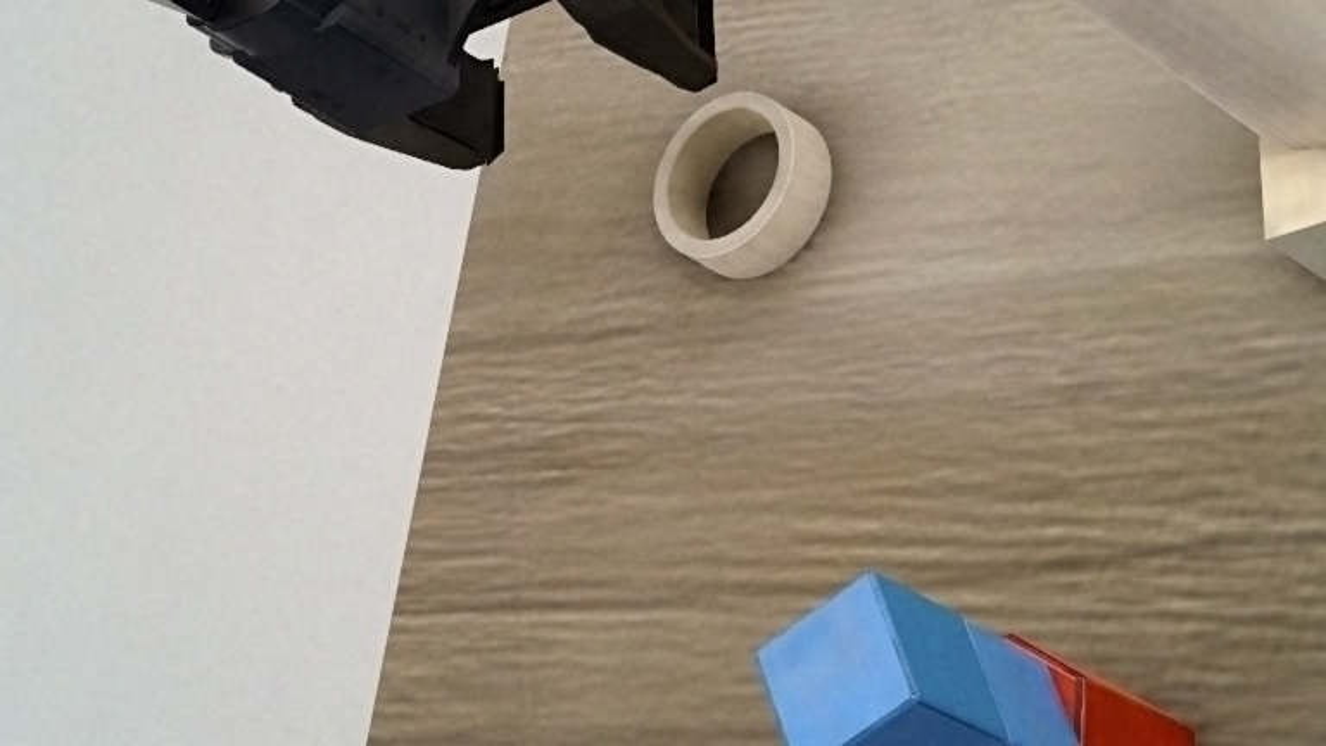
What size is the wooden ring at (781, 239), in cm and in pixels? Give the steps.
Real size: about 4.0 cm
Edge pixels: (698, 262), (786, 109)
Size in pixels = sqrt((786 - 698)^2 + (262 - 109)^2) = 177 px
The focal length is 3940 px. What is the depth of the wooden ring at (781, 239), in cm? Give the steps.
Distance from the camera = focal length * real size / size in pixels = 3940 * 4.0 / 177 = 89.0 cm
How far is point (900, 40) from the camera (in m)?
0.903
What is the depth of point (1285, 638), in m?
0.782
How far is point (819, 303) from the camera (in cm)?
89.1
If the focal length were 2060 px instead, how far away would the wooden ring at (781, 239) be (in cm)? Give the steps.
Distance from the camera = focal length * real size / size in pixels = 2060 * 4.0 / 177 = 46.6 cm
